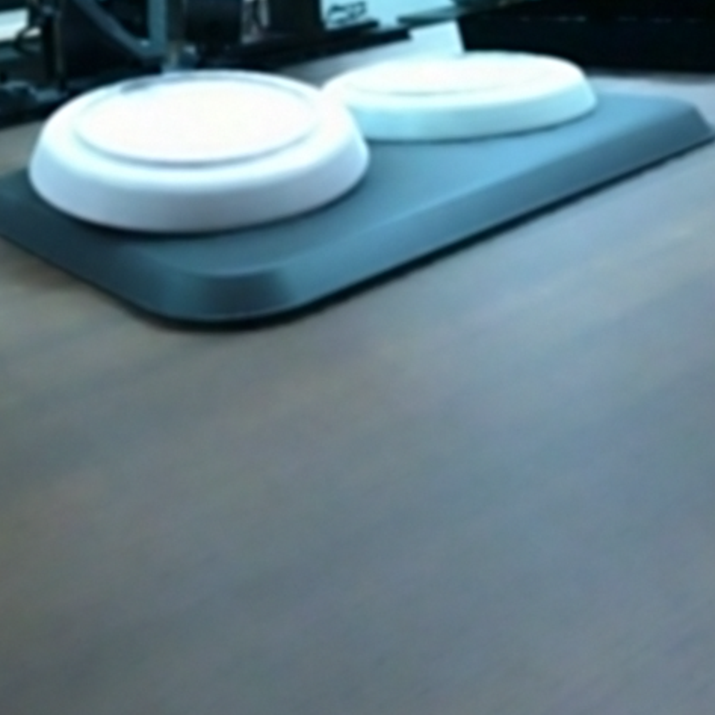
**What's the camera depth reading for point <76, 68>? Round it.**
22 in

**Measure point <375, 179> to the small black tray seen at <582, 32>, straight line. Round it.**
16 in

**So which is further, the large dark grey tray seen at <298, 259> or the small black tray seen at <582, 32>?**
the small black tray

**Say which is nearer to the lens: point <517, 287> or point <180, 402>.**
point <180, 402>

**What distance separates the large dark grey tray seen at <298, 259> from the white plate seen at <118, 144>? Round it.**
5 in

